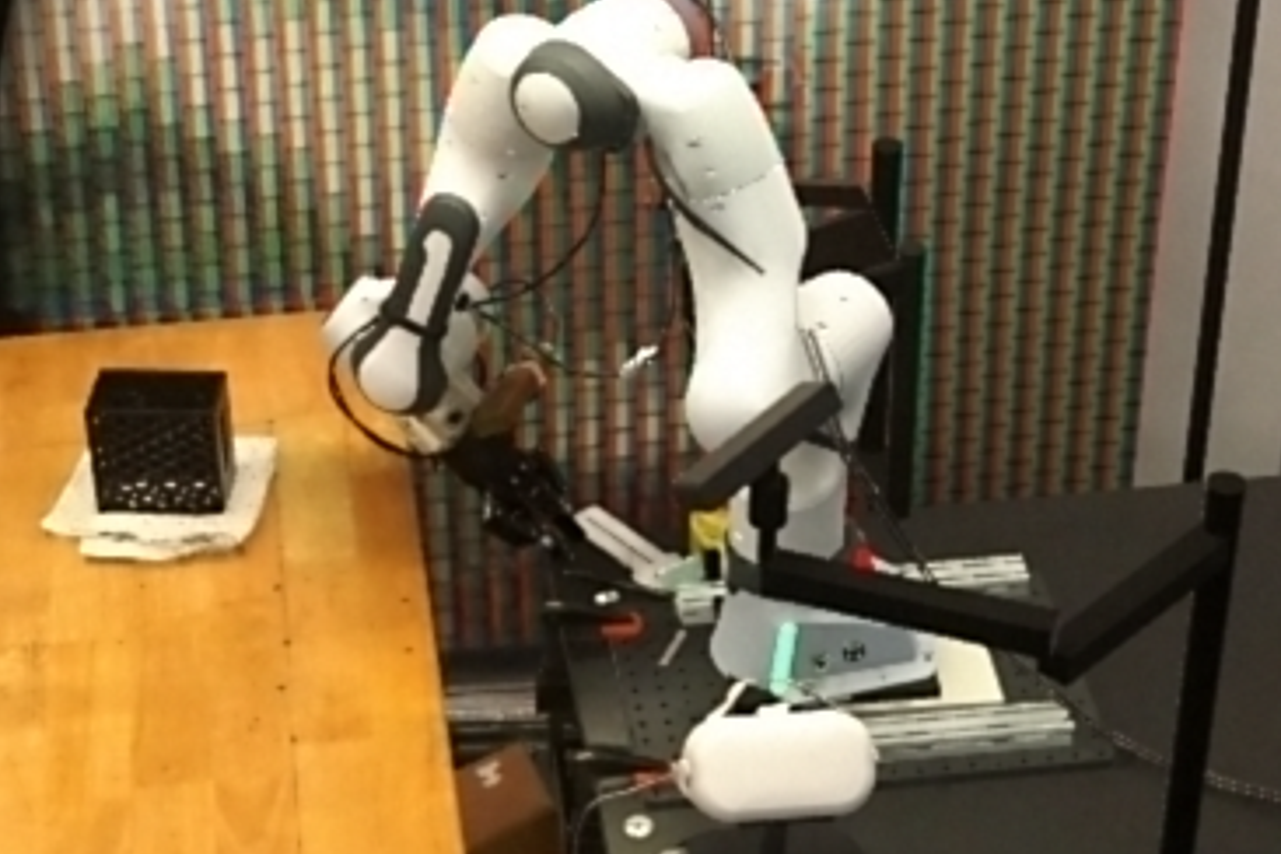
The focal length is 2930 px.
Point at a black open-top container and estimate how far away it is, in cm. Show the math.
Position in the image: (131, 404)
Opposite edges: (88, 442), (234, 442)
Apparent size = 234 - 88 = 146 px
Actual size ~ 15.0 cm
Depth = focal length * actual size / apparent size = 2930 * 15.0 / 146 = 301.0 cm
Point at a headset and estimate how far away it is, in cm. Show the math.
Position in the image: (799, 778)
Opposite edges: (682, 754), (871, 741)
Apparent size = sqrt((871 - 682)**2 + (754 - 741)**2) = 189 px
Actual size ~ 16.5 cm
Depth = focal length * actual size / apparent size = 2930 * 16.5 / 189 = 255.8 cm
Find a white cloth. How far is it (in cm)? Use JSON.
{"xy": [246, 505], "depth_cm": 303.8}
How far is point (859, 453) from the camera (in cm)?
329.6
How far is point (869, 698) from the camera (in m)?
2.832
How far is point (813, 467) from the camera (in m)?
2.743
